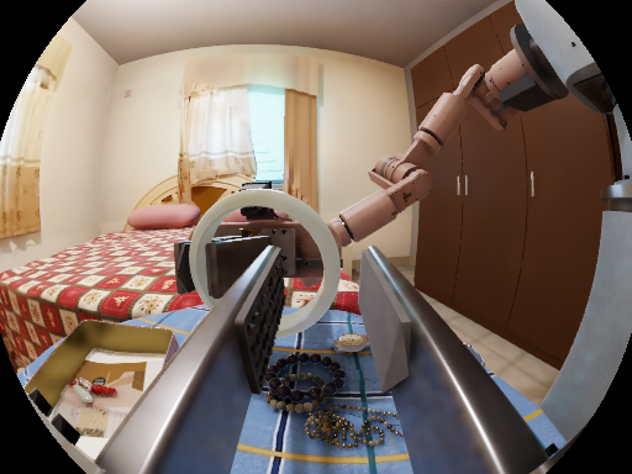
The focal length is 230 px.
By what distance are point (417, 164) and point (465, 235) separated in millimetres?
1285

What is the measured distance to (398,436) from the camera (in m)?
0.138

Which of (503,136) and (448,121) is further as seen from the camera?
(503,136)

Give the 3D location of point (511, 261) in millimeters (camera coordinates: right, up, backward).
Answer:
(1184, -146, -1013)

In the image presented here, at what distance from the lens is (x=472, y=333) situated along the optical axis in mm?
1160

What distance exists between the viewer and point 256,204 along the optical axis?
8.8 cm

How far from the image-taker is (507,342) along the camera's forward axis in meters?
0.965

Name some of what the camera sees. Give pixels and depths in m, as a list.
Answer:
- brown bead necklace [311,419]: 0.163 m
- pink metal tin box [105,335]: 0.199 m
- pale jade bangle [316,309]: 0.096 m
- dark purple bead bracelet [336,379]: 0.208 m
- beige green bead bracelet [269,394]: 0.191 m
- silver wristwatch [347,340]: 0.290 m

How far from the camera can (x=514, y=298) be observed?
0.974 meters

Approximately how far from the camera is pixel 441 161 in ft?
5.241

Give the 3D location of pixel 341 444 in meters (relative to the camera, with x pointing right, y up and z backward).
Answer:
(0.022, -0.178, -0.136)

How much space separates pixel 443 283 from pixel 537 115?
1.427 m

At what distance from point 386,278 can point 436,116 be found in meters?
0.501

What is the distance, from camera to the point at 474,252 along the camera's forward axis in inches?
52.11

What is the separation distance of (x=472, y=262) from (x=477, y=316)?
1.312ft

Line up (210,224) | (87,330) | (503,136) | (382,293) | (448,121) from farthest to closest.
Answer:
(503,136), (448,121), (87,330), (210,224), (382,293)

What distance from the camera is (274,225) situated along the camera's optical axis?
193 millimetres

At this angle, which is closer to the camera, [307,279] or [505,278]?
[307,279]
